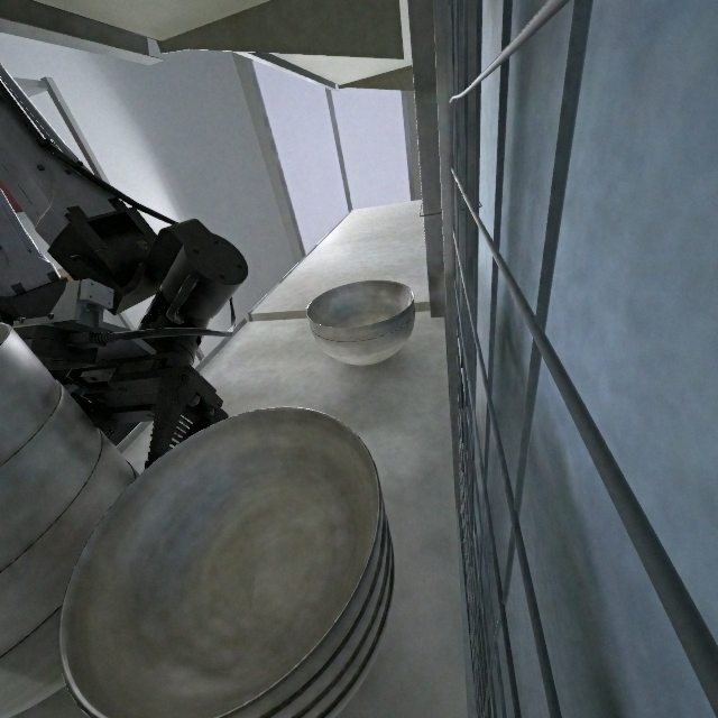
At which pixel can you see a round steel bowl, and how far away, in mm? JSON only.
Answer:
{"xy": [200, 611], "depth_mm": 142}

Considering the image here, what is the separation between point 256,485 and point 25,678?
126 mm

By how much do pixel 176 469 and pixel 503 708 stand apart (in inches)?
7.52

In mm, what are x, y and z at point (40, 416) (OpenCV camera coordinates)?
(-149, 27, 150)

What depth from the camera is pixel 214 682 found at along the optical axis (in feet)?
0.378

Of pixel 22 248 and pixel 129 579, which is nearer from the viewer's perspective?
pixel 129 579

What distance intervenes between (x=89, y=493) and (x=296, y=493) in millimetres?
105

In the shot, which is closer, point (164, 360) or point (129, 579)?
point (129, 579)

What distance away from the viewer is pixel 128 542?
14.7 cm

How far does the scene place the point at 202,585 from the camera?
152 millimetres

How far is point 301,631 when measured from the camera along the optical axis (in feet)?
0.422

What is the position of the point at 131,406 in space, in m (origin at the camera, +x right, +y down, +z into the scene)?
(-0.209, 0.044, 0.295)

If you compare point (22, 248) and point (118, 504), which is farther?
point (22, 248)

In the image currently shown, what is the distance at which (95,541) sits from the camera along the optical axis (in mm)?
135

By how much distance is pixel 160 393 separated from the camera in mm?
238

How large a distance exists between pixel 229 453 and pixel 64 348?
13.8 cm

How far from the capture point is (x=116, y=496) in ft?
0.597

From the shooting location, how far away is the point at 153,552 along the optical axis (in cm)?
15.3
